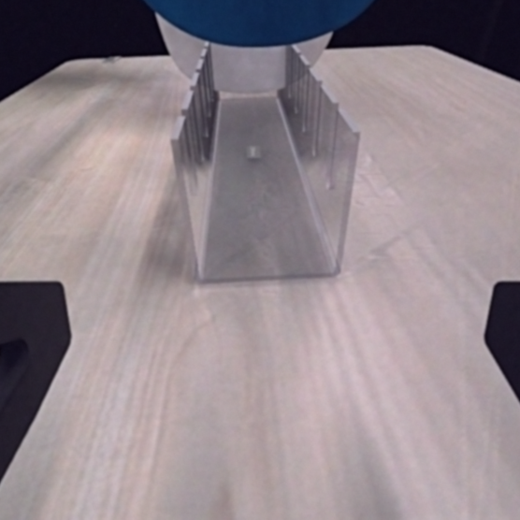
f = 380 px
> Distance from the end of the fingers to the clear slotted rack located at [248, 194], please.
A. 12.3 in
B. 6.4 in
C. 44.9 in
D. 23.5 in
B. 6.4 in
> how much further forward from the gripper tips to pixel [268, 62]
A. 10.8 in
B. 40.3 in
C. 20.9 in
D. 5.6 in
A. 10.8 in
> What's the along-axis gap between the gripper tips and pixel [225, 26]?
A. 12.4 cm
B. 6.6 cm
A. 12.4 cm
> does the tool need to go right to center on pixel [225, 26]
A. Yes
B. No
B. No
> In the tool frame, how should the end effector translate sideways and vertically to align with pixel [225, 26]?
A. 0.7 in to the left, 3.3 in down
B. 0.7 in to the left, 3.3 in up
B. 0.7 in to the left, 3.3 in up
